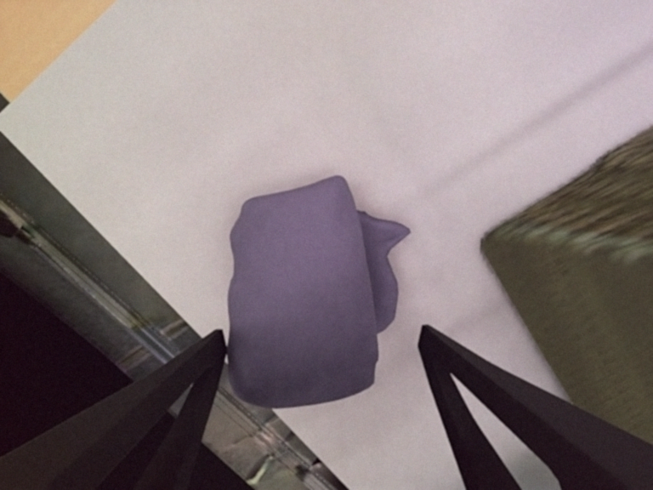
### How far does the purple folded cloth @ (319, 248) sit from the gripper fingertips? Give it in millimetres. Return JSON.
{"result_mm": 43}

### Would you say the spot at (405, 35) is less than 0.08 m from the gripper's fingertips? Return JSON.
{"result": false}

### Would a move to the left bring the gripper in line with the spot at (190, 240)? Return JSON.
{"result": true}

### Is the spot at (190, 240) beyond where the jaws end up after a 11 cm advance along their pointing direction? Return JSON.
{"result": false}

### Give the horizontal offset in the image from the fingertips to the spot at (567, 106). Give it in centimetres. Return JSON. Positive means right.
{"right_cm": 14.2}

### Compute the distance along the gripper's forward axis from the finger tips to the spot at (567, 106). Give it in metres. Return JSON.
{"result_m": 0.068}

